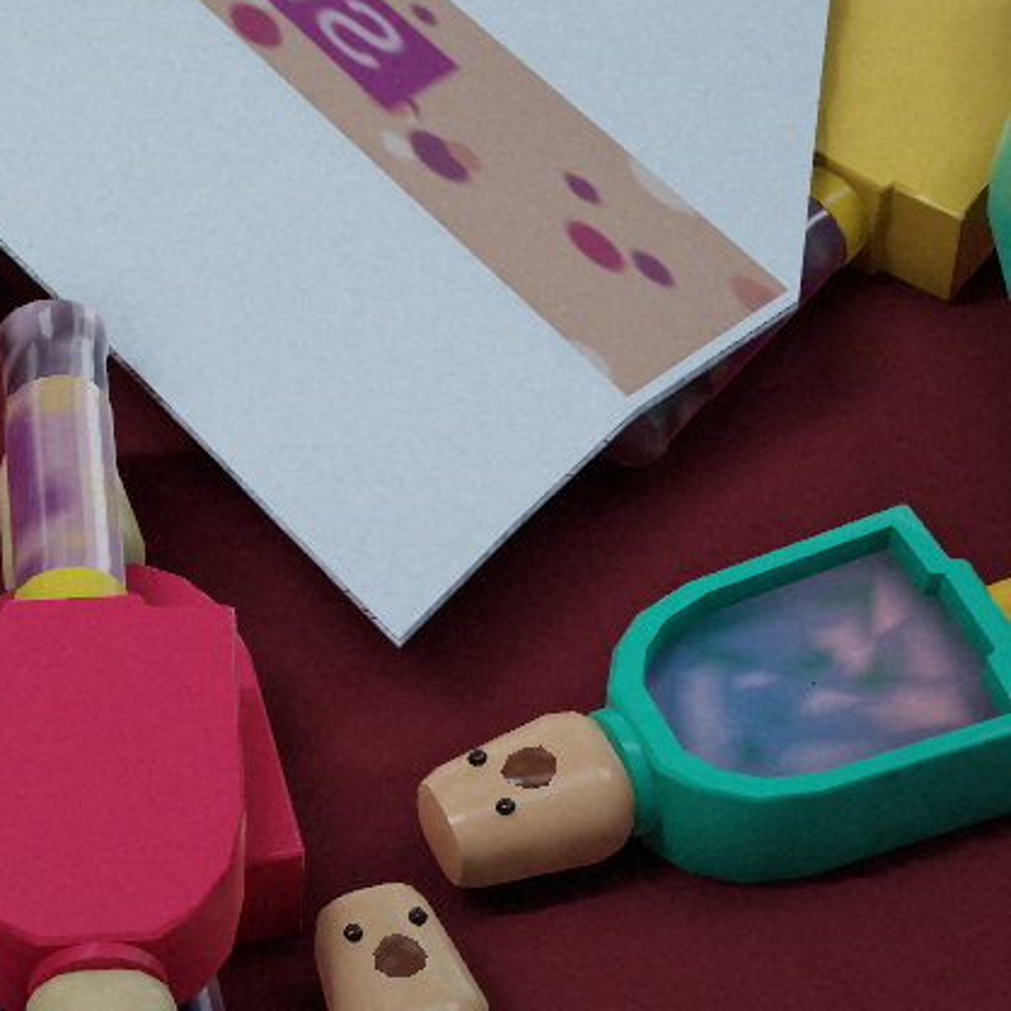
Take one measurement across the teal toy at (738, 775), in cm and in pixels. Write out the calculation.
True size ≈ 5.7 cm
Opposite edges: (679, 587), (772, 879)
Size in the image = √((772 − 679)² + (879 − 587)²) = 306 px
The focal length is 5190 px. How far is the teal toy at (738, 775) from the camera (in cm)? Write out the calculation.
Distance from the camera = focal length × true size ÷ size in the image = 5190 × 5.7 ÷ 306 = 96.7 cm
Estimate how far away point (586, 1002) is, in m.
0.94
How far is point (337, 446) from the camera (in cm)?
98.6
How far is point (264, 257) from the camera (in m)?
1.02
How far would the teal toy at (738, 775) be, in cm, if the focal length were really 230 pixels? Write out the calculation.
Distance from the camera = focal length × true size ÷ size in the image = 230 × 5.7 ÷ 306 = 4.3 cm
